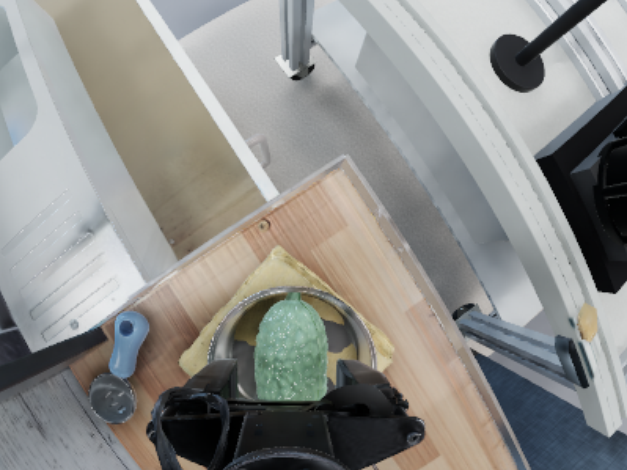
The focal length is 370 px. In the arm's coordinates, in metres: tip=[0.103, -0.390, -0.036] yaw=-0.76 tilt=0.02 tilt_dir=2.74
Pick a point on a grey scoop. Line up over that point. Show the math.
Grey scoop: at (118, 392)
Spot straight below the gripper: (286, 375)
Offset right in the image ≈ -0.120 m
Offset up in the image ≈ -0.037 m
Image right, in the arm's axes = (cos(yaw), sin(yaw)) = (cos(-0.76), sin(-0.76)) = (0.725, -0.689)
Image up, in the arm's axes = (-sin(yaw), cos(yaw)) = (0.689, 0.725)
Move = offset right × image right + offset up × image up = -0.120 × (0.725, -0.689) + (-0.037) × (0.689, 0.725) = (-0.112, 0.056) m
Goal = tip + move = (0.103, -0.390) + (-0.112, 0.056) = (-0.009, -0.334) m
Length of the move = √((-0.112)² + 0.056²) = 0.125 m
Lined up before moving (within 0.02 m)? 0.125 ≥ 0.02, so no
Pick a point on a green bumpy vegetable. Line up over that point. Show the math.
Green bumpy vegetable: at (283, 341)
Spot straight below the gripper: (286, 375)
Offset right in the image ≈ -0.002 m
Offset up in the image ≈ 0.018 m
Image right, in the arm's axes = (cos(yaw), sin(yaw)) = (cos(-0.76), sin(-0.76)) = (0.725, -0.689)
Image up, in the arm's axes = (-sin(yaw), cos(yaw)) = (0.689, 0.725)
Move = offset right × image right + offset up × image up = -0.002 × (0.725, -0.689) + 0.018 × (0.689, 0.725) = (0.011, 0.014) m
Goal = tip + move = (0.103, -0.390) + (0.011, 0.014) = (0.114, -0.376) m
Length of the move = √(0.011² + 0.014²) = 0.018 m
Lined up before moving (within 0.02 m)? 0.018 < 0.02, so yes
